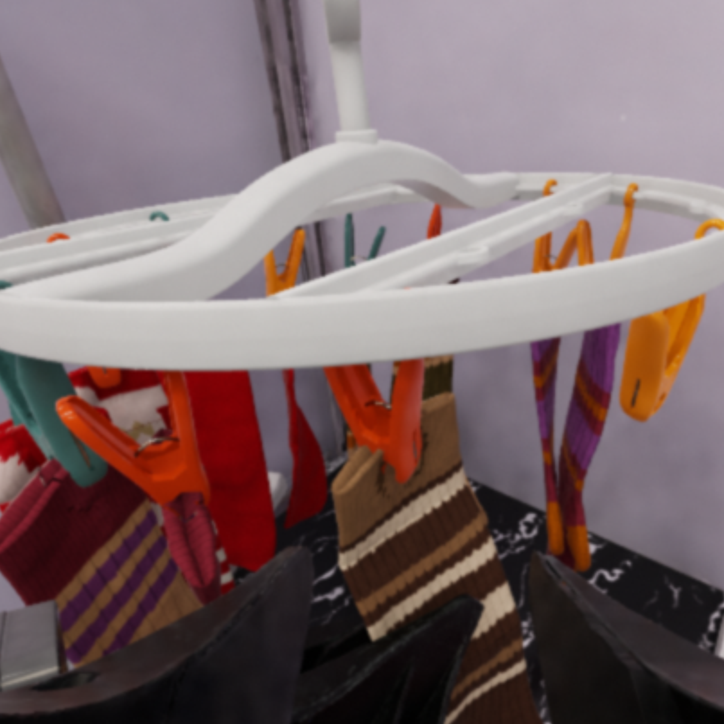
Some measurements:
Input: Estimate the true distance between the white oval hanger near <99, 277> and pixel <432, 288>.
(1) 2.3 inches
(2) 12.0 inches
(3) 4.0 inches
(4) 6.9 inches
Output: 3
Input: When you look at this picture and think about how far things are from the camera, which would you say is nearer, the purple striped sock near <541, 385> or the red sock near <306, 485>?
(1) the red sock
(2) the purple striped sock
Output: 2
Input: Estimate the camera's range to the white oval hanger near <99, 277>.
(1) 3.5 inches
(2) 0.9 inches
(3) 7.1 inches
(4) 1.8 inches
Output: 3
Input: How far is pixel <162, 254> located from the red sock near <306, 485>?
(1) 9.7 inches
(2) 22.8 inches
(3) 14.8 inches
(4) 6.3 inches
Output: 3
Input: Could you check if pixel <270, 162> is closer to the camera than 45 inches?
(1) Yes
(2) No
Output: 1
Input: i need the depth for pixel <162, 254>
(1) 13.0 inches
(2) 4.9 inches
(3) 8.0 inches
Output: 3
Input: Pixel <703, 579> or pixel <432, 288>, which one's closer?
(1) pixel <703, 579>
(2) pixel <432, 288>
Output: 2
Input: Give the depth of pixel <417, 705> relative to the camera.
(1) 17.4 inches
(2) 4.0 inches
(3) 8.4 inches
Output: 3
